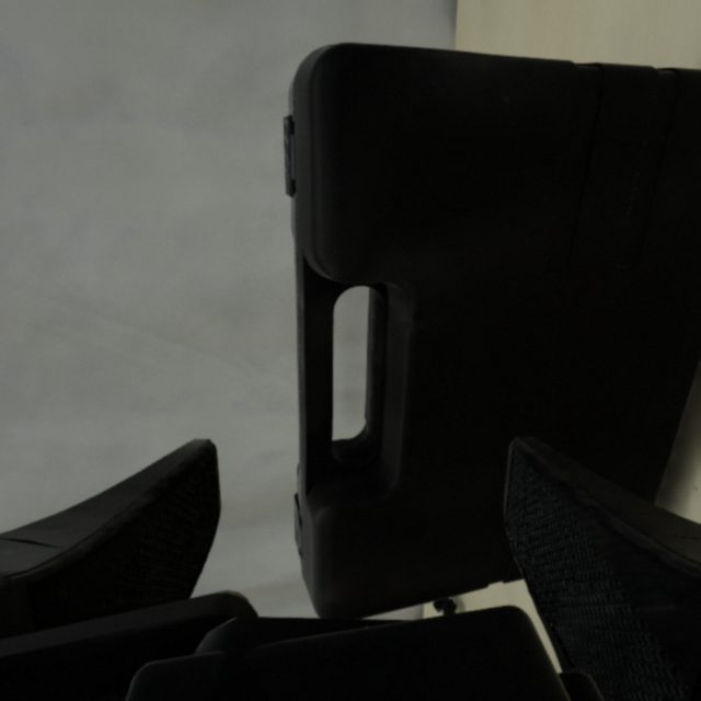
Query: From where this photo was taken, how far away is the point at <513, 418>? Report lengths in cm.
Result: The point at <513, 418> has a depth from the camera of 24.3 centimetres.
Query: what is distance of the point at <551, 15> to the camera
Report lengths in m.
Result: The point at <551, 15> lies at roughly 0.367 metres from the camera.
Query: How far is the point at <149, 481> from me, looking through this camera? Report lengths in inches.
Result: Measured from the camera, the point at <149, 481> is 3.7 inches away.
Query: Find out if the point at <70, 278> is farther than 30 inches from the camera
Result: no
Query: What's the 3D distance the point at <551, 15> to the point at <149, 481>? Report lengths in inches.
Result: The distance separating the point at <551, 15> and the point at <149, 481> is roughly 16.7 inches.
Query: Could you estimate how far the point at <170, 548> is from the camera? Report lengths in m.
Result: In camera coordinates, the point at <170, 548> has a depth of 0.096 metres.
